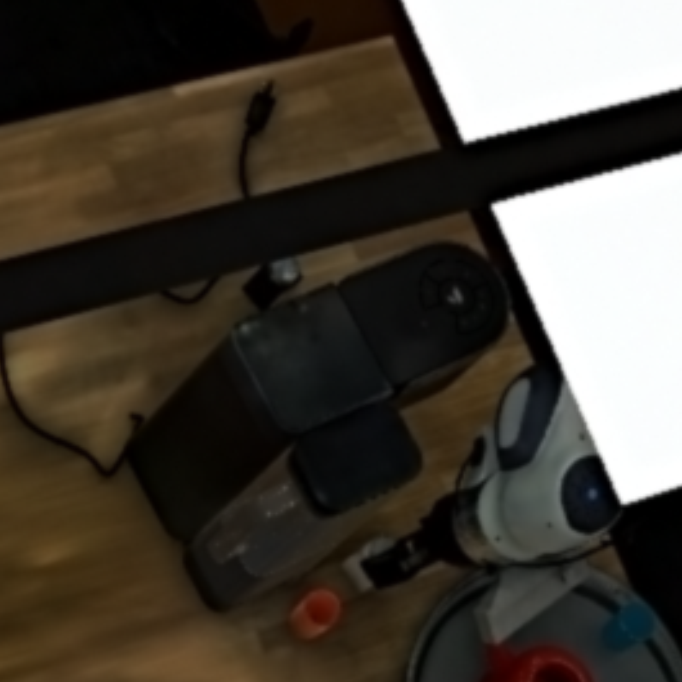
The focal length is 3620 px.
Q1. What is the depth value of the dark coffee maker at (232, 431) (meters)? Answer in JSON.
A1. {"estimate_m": 3.39}

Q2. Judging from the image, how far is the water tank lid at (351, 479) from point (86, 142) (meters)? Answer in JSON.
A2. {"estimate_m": 0.57}

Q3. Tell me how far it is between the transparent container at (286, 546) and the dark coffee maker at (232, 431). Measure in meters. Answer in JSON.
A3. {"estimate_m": 0.12}

